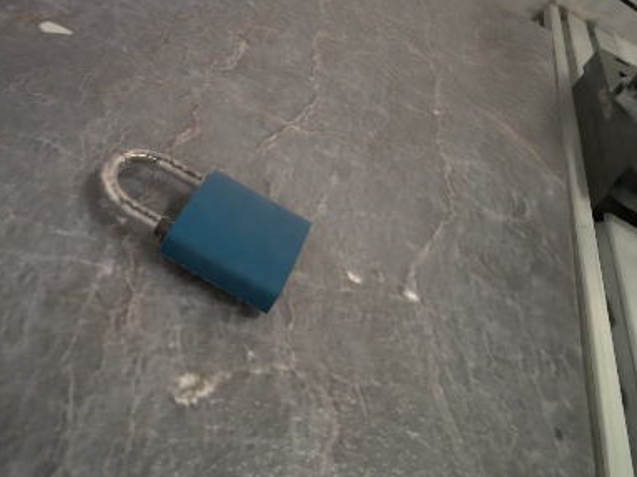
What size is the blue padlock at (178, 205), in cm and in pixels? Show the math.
True size ≈ 6.1 cm
Edge pixels: (103, 163), (292, 270)
Size in the image = sqrt((292 - 103)^2 + (270 - 163)^2) = 217 px
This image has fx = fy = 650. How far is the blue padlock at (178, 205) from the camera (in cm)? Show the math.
Depth = focal length * true size / size in the image = 650 * 6.1 / 217 = 18.3 cm
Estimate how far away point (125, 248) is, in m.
0.18
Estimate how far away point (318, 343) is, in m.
0.18
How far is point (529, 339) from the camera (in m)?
0.22
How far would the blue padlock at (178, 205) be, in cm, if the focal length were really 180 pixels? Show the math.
Depth = focal length * true size / size in the image = 180 * 6.1 / 217 = 5.1 cm
